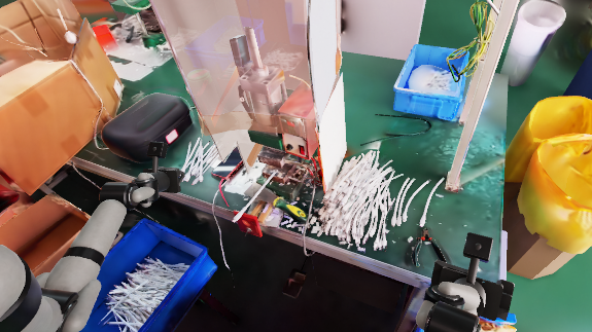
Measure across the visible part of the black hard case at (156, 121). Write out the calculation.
Real size ≈ 30.3 cm
Edge pixels: (113, 152), (187, 101)
Size in pixels = √((187 − 113)² + (152 − 101)²) = 90 px
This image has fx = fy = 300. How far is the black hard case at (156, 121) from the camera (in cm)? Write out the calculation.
Distance from the camera = focal length × real size / size in pixels = 300 × 30.3 / 90 = 101.0 cm
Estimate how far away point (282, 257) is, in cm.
160.5
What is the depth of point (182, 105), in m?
1.103
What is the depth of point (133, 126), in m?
1.004
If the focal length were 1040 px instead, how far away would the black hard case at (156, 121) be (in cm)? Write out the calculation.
Distance from the camera = focal length × real size / size in pixels = 1040 × 30.3 / 90 = 350.1 cm
